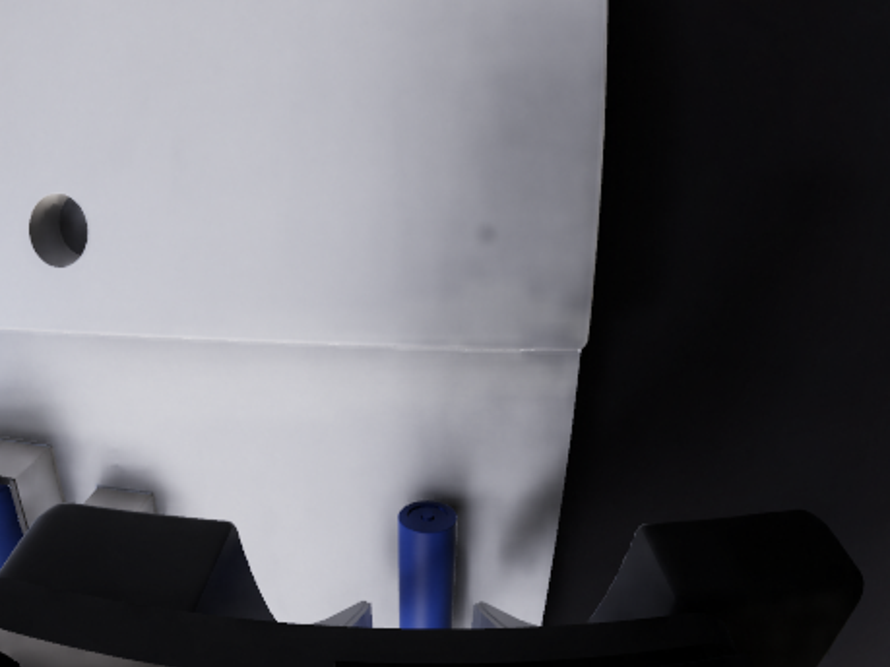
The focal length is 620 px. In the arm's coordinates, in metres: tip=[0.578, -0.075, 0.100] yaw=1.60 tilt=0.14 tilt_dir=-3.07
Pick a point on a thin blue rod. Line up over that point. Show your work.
Thin blue rod: at (425, 524)
Spot straight below the gripper: (422, 583)
Error right in the picture ≈ 0.001 m
Error up in the picture ≈ 0.028 m
Picture right, in the arm's axes = (cos(yaw), sin(yaw)) = (cos(1.60), sin(1.60)) = (-0.029, 1.000)
Picture up, in the arm's axes = (-sin(yaw), cos(yaw)) = (-1.000, -0.029)
Move = error right × picture right + error up × picture up = 0.001 × (-0.029, 1.000) + 0.028 × (-1.000, -0.029) = (-0.028, 0.000) m
Goal = tip + move = (0.578, -0.075) + (-0.028, 0.000) = (0.550, -0.075) m
Distance to move = √((-0.028)² + 0.000²) = 0.028 m
Lined up already (within 0.02 m)? 0.028 ≥ 0.02, so no
